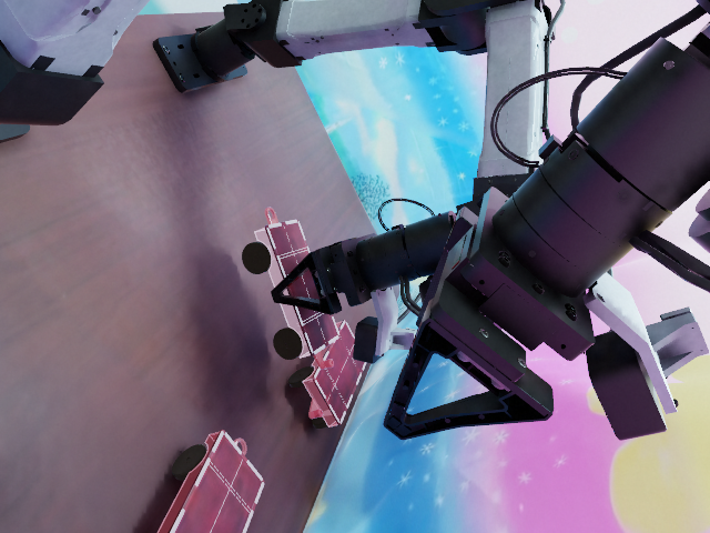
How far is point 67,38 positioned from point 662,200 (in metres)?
0.320

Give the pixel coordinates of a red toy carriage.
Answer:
[285,245]

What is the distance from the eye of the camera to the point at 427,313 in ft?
0.801

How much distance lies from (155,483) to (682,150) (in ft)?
1.558

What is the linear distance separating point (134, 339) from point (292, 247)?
20.1 cm

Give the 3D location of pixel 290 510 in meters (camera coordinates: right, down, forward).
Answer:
(-0.074, 0.276, 0.662)

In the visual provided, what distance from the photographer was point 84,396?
0.476 m

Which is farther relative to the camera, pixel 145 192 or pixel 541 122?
pixel 145 192

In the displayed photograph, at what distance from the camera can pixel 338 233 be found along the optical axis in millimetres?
1042

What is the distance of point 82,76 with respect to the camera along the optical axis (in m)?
0.370

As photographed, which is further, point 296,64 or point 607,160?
point 296,64

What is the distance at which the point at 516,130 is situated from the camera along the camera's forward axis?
21.86 inches

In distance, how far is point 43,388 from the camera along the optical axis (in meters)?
0.447

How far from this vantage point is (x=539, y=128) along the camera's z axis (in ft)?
1.848

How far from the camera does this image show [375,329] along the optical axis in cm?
60.7

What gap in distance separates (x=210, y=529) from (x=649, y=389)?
14.71 inches

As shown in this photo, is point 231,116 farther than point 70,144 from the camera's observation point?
Yes

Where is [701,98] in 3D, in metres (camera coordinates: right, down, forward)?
(0.131, -0.063, 0.220)
